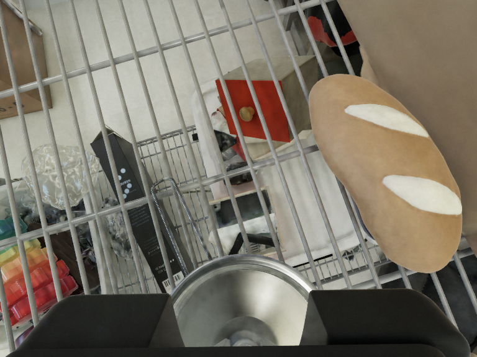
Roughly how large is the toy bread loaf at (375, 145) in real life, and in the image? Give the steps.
True span: about 13.4 cm
Edge pixels: (332, 75), (448, 262)
Span in the image = sqrt((448 - 332)^2 + (262 - 75)^2) = 220 px
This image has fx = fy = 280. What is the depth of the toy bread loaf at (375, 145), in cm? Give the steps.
Distance from the camera = focal length * true span / span in the image = 280 * 13.4 / 220 = 17.1 cm
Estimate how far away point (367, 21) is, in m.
0.216
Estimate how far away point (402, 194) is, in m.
0.159
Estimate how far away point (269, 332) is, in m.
0.149
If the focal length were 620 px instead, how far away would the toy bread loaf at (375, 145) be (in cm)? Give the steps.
Distance from the camera = focal length * true span / span in the image = 620 * 13.4 / 220 = 37.8 cm
